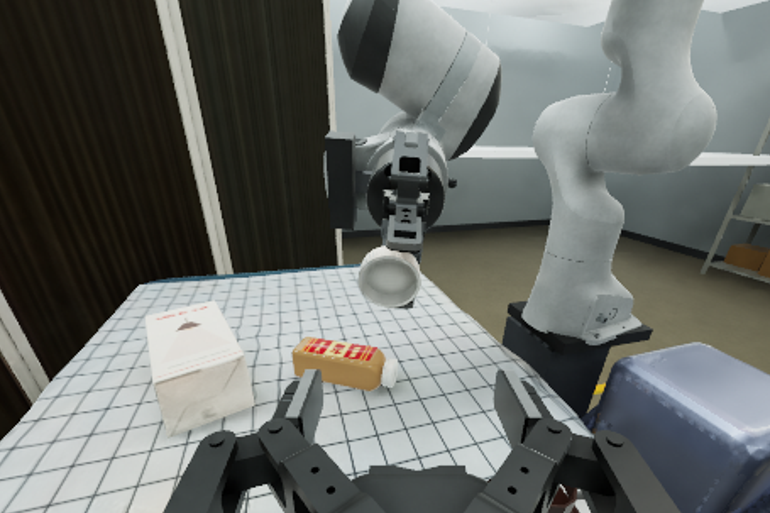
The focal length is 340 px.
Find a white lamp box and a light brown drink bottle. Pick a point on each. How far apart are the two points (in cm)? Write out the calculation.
White lamp box: at (187, 383), depth ≈ 41.1 cm
Light brown drink bottle: at (337, 359), depth ≈ 49.8 cm
Offset in the image plane ≈ 16.7 cm
Depth offset = 49.8 - 41.1 = 8.7 cm
Straight-line distance = √(offset in the image plane² + depth offset²) = √(16.7² + 8.7²) = 18.8 cm
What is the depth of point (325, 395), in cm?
50.0
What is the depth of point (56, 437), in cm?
42.1
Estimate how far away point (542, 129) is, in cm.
58.0
